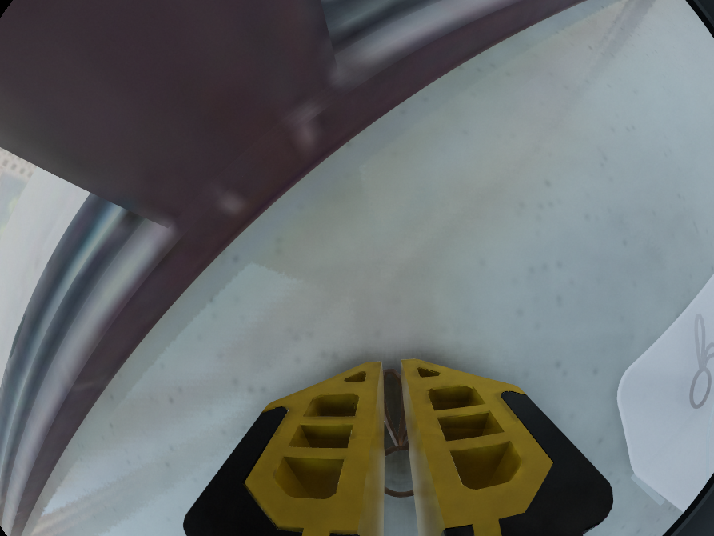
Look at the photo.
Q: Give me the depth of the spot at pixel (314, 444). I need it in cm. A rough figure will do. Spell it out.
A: Six centimetres
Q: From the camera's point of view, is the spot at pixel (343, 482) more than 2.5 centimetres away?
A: Yes
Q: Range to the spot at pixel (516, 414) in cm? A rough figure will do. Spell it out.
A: Five centimetres
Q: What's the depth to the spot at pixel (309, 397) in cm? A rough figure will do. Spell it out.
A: Seven centimetres
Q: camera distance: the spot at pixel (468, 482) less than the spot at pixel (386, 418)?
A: Yes
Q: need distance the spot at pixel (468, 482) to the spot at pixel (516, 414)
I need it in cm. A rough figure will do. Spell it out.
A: Two centimetres
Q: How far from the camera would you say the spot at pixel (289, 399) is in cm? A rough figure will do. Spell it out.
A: Seven centimetres
